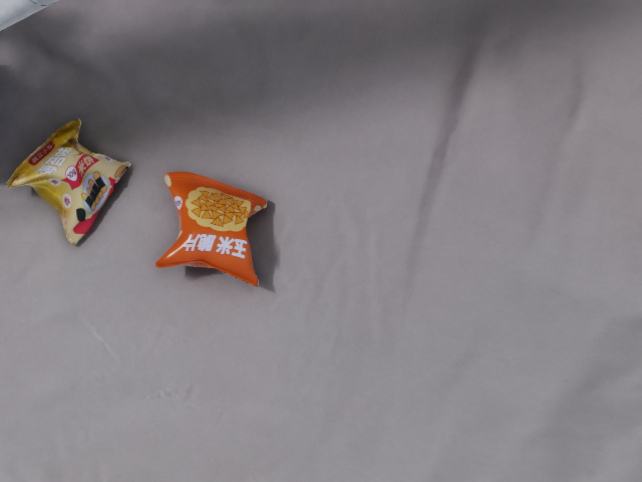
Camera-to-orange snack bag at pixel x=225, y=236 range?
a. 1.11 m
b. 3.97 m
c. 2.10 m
c

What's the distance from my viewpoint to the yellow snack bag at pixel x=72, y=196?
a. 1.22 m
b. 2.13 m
b

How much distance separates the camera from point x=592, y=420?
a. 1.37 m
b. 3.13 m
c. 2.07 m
c

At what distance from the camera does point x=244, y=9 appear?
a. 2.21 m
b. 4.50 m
a

